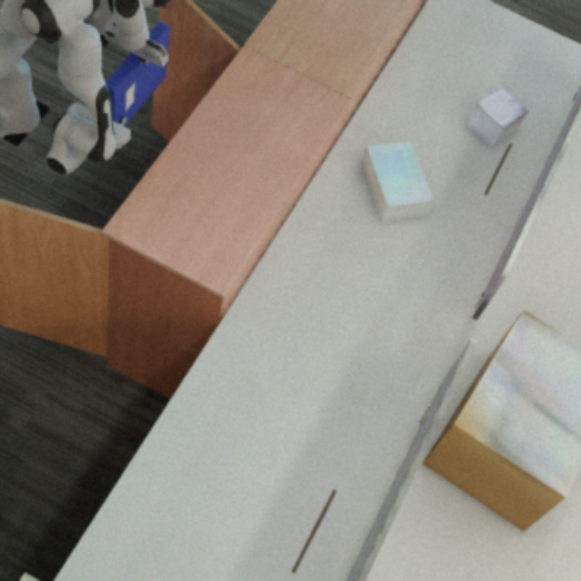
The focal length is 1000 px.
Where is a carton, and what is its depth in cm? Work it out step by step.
Location: (494, 440)
Edges: (480, 502), (578, 344)
Size in the image = sqrt((578 - 480)**2 + (502 - 344)**2) = 186 px
Actual size ~ 52.6 cm
Distance = focal length * actual size / size in the image = 1000 * 52.6 / 186 = 282.8 cm
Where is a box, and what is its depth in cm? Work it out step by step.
Location: (504, 121)
Edges: (478, 136), (515, 98)
Size in the image = sqrt((515 - 478)**2 + (136 - 98)**2) = 53 px
Actual size ~ 18.1 cm
Distance = focal length * actual size / size in the image = 1000 * 18.1 / 53 = 341.5 cm
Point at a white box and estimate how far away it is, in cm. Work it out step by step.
Location: (392, 185)
Edges: (384, 143), (409, 217)
Size in the image = sqrt((409 - 384)**2 + (217 - 143)**2) = 78 px
Actual size ~ 26.7 cm
Distance = focal length * actual size / size in the image = 1000 * 26.7 / 78 = 342.3 cm
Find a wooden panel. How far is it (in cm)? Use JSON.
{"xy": [39, 257], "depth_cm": 318.7}
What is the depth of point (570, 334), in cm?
321.1
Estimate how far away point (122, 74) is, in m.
2.99
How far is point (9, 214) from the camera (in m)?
3.01
